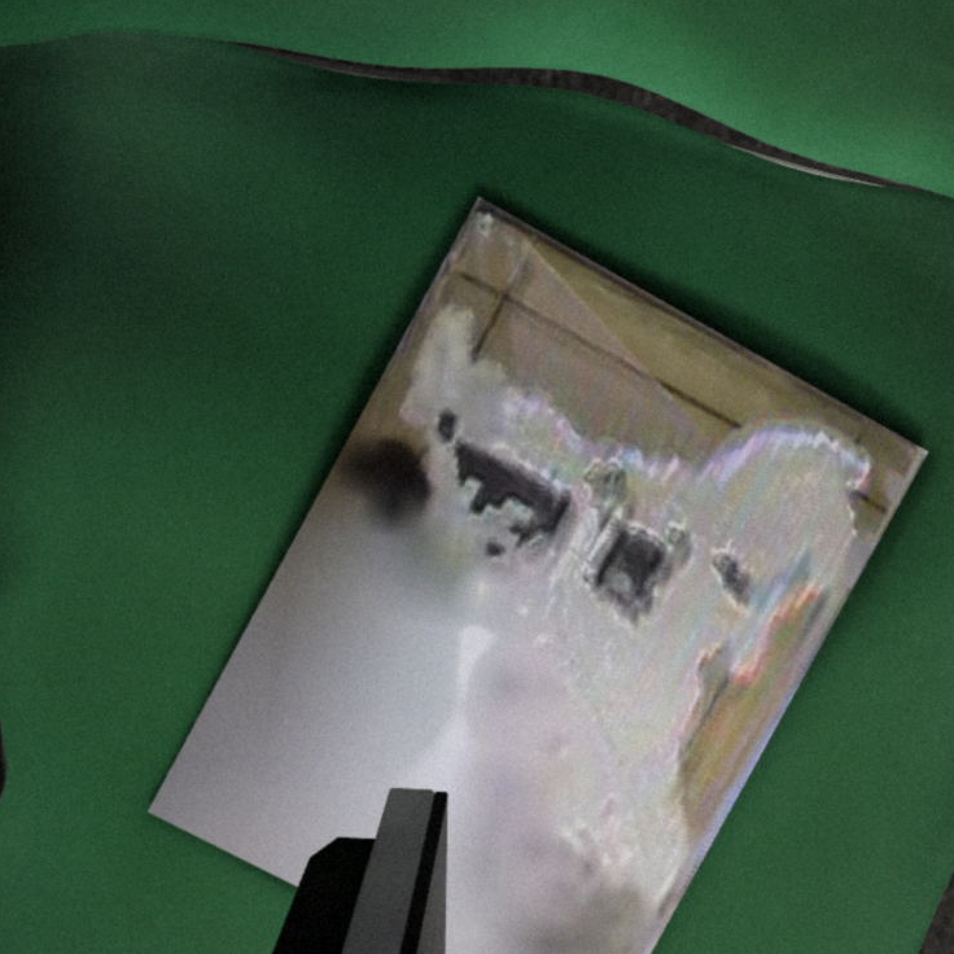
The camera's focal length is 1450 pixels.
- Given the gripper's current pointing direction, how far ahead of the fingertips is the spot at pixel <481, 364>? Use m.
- 0.440 metres
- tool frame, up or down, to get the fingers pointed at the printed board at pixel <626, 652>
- down
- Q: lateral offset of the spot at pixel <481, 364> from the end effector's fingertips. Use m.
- left: 0.065 metres
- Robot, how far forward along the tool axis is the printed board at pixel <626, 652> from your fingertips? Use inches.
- 16.8 inches
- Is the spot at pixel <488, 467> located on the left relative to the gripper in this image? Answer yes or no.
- yes
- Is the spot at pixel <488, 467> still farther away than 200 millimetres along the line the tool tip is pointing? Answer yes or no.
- yes
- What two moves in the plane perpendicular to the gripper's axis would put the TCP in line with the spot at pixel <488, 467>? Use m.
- left: 0.063 metres; down: 0.042 metres
